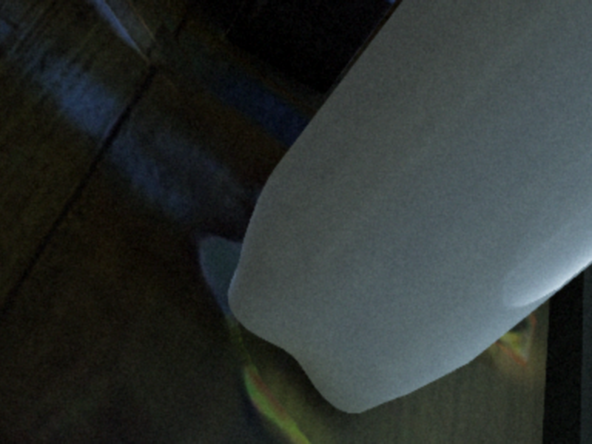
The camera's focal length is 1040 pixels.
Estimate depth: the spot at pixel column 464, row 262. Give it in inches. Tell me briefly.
Roughly 10 inches.
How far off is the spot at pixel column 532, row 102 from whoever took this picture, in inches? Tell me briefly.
9 inches from the camera.
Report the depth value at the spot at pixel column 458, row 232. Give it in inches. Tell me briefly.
Around 10 inches.
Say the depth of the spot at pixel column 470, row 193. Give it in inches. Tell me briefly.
The spot at pixel column 470, row 193 sits about 10 inches away.
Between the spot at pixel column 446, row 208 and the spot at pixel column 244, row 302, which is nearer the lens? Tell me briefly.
I'd say the spot at pixel column 446, row 208.
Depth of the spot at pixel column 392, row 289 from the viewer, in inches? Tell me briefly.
Estimated at 11 inches.
